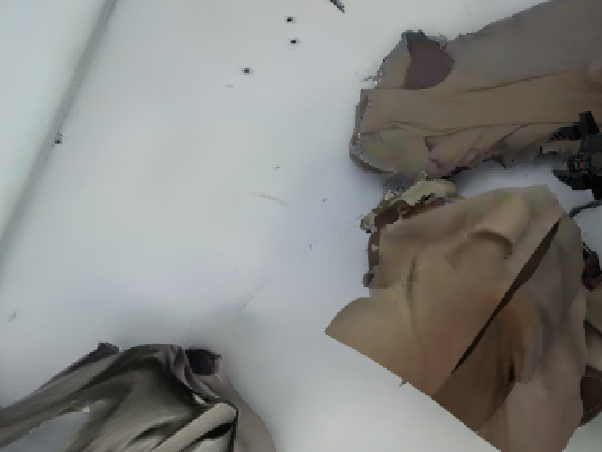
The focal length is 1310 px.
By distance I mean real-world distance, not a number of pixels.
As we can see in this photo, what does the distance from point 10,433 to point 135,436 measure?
0.223 m

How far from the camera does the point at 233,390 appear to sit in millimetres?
2276

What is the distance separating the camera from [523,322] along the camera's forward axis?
195.5cm

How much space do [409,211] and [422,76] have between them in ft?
1.377

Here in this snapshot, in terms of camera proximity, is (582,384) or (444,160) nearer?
(582,384)

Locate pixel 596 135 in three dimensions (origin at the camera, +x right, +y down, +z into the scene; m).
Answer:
(0.491, -0.150, 2.166)

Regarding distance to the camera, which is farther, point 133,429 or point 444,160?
point 444,160

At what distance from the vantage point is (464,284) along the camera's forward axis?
1.968 meters

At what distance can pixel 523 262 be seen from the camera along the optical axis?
194.5 centimetres

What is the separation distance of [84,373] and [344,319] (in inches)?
18.92

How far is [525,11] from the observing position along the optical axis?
2414mm

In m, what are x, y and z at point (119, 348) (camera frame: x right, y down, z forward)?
(-0.318, 0.214, 2.300)

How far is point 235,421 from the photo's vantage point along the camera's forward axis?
210.0cm

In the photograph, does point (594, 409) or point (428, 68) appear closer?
point (594, 409)

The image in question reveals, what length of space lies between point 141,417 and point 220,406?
0.438 ft

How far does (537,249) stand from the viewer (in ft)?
6.528

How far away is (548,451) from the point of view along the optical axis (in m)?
1.987
